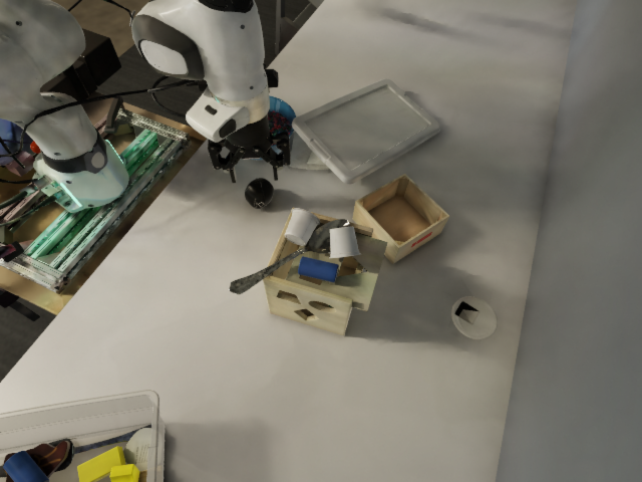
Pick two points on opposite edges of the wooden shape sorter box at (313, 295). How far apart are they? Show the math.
Real size ≈ 14.0 cm
Edge pixels: (262, 280), (351, 307)
Size in pixels = √((351 - 262)² + (307 - 280)²) = 93 px
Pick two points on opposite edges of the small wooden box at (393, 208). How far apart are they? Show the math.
Real size ≈ 14.5 cm
Edge pixels: (376, 189), (424, 243)
Size in pixels = √((424 - 376)² + (243 - 189)²) = 72 px
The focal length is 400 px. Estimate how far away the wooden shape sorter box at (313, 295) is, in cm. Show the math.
Depth = focal length · real size / size in pixels = 400 · 14.0 / 93 = 60.2 cm
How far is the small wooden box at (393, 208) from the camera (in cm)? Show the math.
Depth = focal length · real size / size in pixels = 400 · 14.5 / 72 = 80.6 cm
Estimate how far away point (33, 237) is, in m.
0.93
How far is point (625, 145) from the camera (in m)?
0.59
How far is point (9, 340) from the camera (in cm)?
172.7
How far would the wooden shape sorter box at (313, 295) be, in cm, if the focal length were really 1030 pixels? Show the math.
Depth = focal length · real size / size in pixels = 1030 · 14.0 / 93 = 155.1 cm
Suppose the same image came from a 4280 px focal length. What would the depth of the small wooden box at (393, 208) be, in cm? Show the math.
Depth = focal length · real size / size in pixels = 4280 · 14.5 / 72 = 861.9 cm
